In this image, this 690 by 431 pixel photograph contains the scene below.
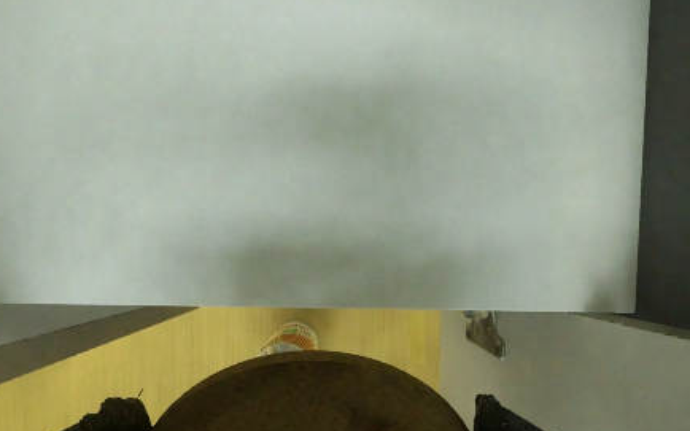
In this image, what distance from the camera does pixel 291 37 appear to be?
16.5 cm

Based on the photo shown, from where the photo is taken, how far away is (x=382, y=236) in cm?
15.4

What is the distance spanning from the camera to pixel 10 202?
0.148m

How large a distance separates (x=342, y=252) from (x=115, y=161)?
0.333ft

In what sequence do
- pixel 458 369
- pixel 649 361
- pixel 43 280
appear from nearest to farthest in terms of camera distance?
1. pixel 649 361
2. pixel 43 280
3. pixel 458 369

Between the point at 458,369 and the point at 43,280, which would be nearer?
the point at 43,280

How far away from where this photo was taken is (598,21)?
6.82 inches

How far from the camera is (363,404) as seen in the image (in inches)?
3.25

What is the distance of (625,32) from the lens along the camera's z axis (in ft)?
0.568

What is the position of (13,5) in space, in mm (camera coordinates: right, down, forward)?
(-134, -81, 160)

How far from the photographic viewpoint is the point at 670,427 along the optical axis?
0.350 ft

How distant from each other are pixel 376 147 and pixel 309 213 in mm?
41

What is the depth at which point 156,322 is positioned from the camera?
9.82 inches

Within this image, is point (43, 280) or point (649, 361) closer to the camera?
point (649, 361)

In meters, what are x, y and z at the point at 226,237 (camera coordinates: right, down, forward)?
(-0.050, 0.012, 0.151)

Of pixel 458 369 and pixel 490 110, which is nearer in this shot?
pixel 490 110

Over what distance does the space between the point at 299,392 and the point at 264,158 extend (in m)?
0.102

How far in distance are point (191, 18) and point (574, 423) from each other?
0.800 ft

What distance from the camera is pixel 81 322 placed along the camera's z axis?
17.7 centimetres

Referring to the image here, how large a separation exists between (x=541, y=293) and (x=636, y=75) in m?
0.106

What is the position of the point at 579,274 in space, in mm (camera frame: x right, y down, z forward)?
(105, 29, 156)

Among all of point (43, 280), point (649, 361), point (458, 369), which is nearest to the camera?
point (649, 361)
